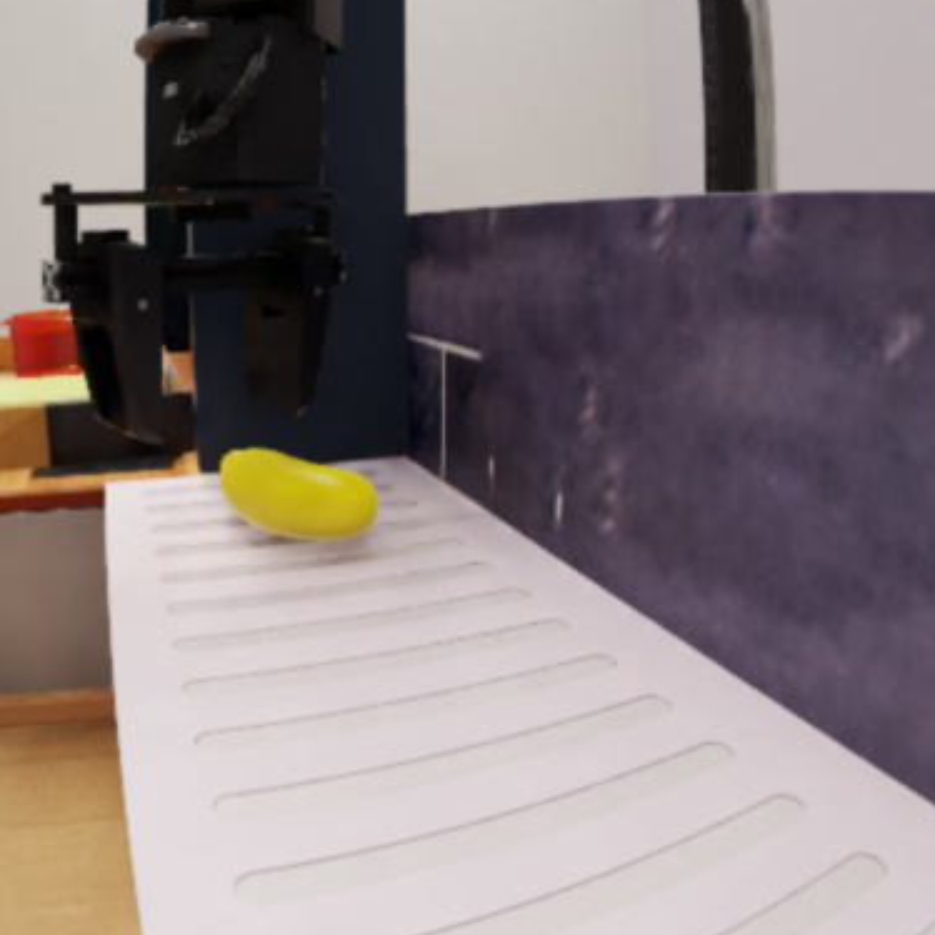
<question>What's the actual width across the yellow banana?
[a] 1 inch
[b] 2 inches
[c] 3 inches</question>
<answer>[a]</answer>
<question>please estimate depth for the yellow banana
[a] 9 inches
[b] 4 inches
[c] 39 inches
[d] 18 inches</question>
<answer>[a]</answer>
